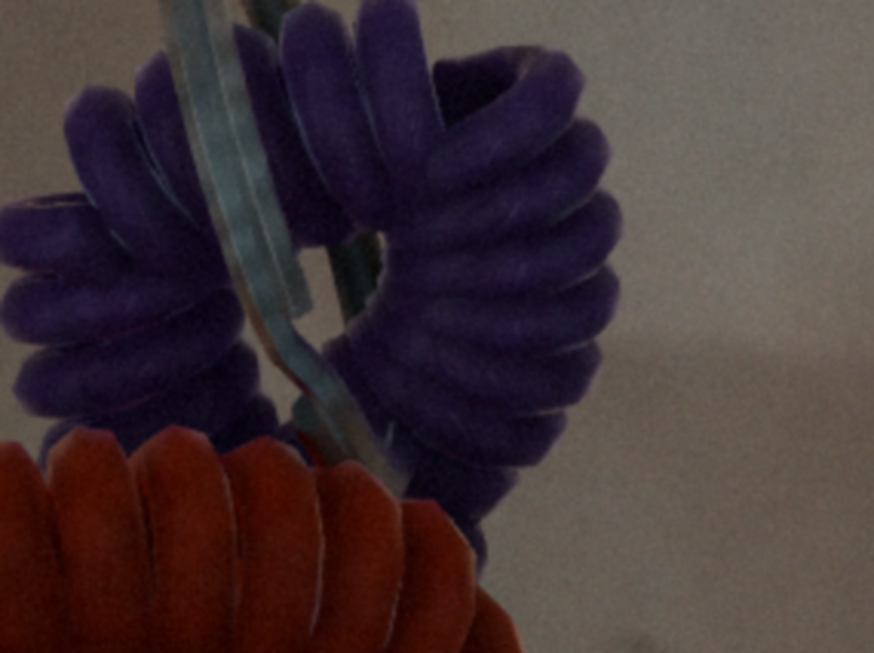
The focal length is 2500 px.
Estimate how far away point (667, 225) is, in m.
0.210
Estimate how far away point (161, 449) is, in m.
0.083
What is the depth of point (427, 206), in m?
0.096
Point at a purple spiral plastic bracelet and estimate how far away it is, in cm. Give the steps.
Location: (461, 369)
Edges: (64, 136), (582, 395)
Size in the image = sqrt((582 - 64)**2 + (395 - 136)**2) = 579 px
Actual size ~ 2.2 cm
Depth = focal length * actual size / size in the image = 2500 * 2.2 / 579 = 9.5 cm
